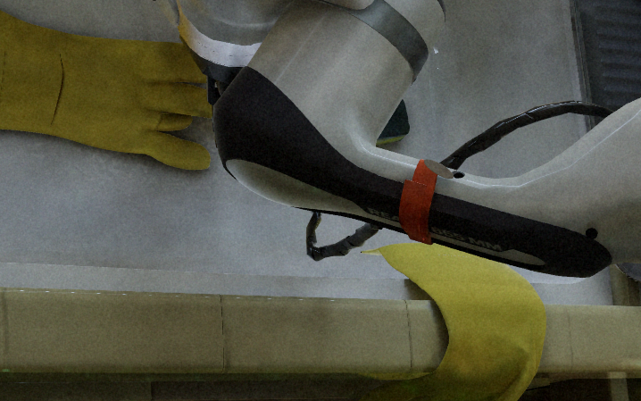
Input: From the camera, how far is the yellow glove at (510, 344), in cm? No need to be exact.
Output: 109 centimeters
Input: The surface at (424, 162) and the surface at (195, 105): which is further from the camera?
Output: the surface at (195, 105)
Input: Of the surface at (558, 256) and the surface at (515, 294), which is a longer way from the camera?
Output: the surface at (515, 294)
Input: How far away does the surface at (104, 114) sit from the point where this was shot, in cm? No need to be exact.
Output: 117 centimeters
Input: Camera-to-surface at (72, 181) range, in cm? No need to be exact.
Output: 116 centimeters
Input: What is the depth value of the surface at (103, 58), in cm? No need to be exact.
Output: 118 centimeters
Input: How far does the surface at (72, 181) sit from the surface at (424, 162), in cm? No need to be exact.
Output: 41 centimeters
